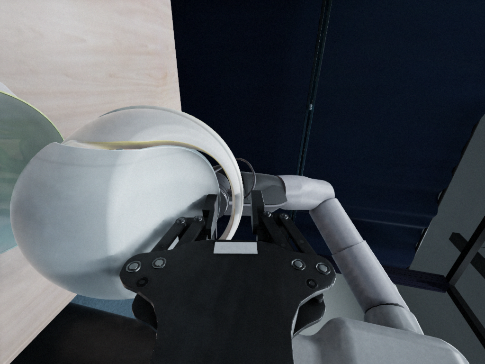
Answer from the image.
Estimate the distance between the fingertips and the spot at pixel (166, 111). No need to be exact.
about 8 cm

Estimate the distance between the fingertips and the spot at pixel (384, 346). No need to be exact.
about 38 cm

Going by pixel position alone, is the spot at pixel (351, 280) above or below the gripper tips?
below

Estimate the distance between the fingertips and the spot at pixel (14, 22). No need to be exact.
about 36 cm

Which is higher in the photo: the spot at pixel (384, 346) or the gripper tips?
the gripper tips

